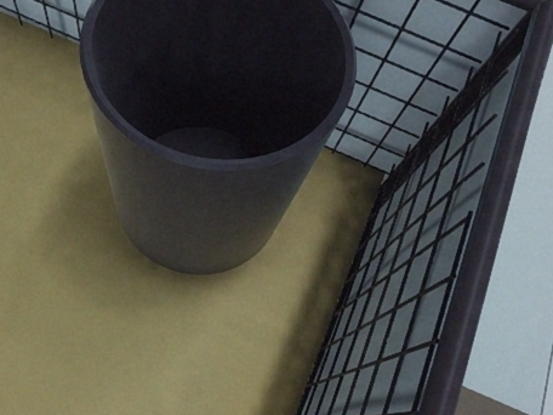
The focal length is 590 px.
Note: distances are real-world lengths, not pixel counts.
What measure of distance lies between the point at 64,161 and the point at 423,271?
12.6cm

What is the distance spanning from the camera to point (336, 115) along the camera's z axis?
126 mm

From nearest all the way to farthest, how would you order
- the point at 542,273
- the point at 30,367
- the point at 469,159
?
the point at 469,159 < the point at 30,367 < the point at 542,273

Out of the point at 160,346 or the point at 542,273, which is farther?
the point at 542,273

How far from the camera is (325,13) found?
0.139m

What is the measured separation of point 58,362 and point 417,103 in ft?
0.440

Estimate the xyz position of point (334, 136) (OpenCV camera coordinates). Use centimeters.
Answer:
(2.1, -2.6, 21.5)

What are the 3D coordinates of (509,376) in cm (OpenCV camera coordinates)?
(13.8, 10.0, 36.7)

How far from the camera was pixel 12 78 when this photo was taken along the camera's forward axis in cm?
21.0

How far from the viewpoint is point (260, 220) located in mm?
155

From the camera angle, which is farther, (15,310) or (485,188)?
(15,310)

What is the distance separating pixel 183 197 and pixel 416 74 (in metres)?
0.081

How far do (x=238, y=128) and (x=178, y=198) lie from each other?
78mm

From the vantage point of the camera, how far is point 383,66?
17.5 cm

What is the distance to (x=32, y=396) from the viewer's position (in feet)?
0.564

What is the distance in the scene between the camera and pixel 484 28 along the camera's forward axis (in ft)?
0.494

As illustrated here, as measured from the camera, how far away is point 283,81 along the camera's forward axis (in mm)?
171

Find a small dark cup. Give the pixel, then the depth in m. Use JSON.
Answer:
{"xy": [178, 86], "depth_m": 0.185}
